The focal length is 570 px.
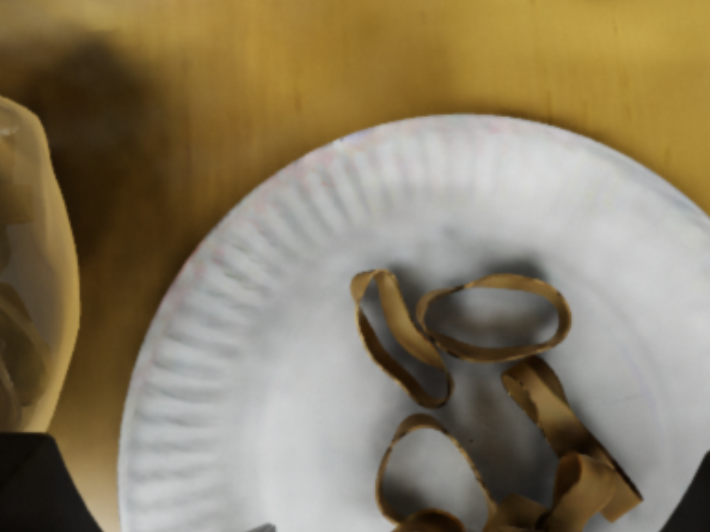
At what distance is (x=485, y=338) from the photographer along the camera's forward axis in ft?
0.654

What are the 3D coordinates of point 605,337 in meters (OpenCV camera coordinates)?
(0.088, 0.025, 0.199)

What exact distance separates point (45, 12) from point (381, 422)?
20.4cm

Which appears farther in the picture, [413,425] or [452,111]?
[452,111]

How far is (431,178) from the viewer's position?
201 mm

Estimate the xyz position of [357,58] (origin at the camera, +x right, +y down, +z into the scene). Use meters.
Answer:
(0.001, -0.081, 0.218)

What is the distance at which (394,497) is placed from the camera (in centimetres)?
19.2

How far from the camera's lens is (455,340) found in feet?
0.636

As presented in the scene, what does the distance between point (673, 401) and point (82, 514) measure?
0.198m

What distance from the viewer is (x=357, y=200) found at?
200 millimetres

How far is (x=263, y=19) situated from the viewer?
0.724ft

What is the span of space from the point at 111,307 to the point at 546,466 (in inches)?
6.38

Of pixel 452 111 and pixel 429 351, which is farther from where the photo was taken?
pixel 452 111

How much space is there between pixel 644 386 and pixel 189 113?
19.3 cm

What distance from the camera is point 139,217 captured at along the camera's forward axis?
0.211 metres

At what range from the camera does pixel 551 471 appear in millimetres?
193
